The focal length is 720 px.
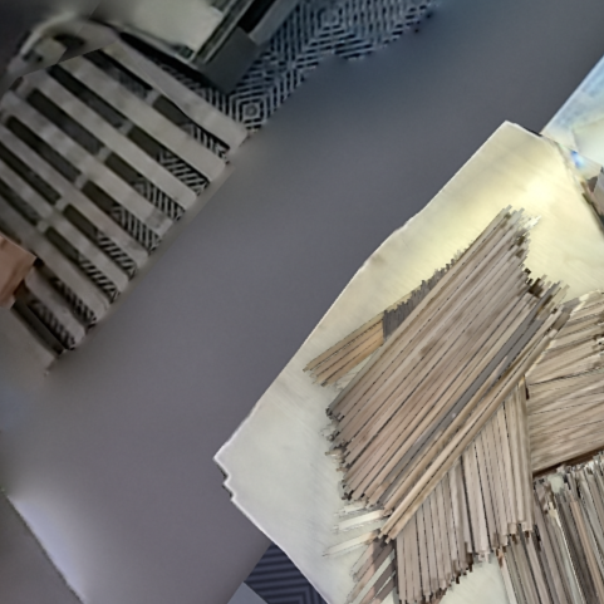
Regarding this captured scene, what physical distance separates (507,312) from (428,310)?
12.8 cm

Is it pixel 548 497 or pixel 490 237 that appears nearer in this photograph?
pixel 548 497

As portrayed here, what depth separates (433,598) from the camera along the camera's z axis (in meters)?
1.150

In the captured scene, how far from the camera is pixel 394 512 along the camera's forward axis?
45.56 inches

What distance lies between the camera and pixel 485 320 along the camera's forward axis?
1.193 m

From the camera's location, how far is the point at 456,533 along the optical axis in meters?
1.128

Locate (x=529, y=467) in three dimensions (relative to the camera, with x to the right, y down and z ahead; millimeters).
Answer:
(352, 256, 1120)

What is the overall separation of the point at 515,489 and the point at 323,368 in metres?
0.371

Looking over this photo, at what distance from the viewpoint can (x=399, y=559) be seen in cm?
114.6

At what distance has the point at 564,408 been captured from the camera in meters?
1.141

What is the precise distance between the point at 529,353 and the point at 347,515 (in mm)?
403

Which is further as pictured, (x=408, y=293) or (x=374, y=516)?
(x=408, y=293)

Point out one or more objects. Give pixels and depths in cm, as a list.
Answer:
- tan wooden stick [575, 512]: 109.4 cm

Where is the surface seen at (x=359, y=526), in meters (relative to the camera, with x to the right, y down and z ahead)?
(0.097, 0.376, 1.204)

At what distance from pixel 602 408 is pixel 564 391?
0.196ft

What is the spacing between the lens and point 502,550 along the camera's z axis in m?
1.102

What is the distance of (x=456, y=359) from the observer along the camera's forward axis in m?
1.191
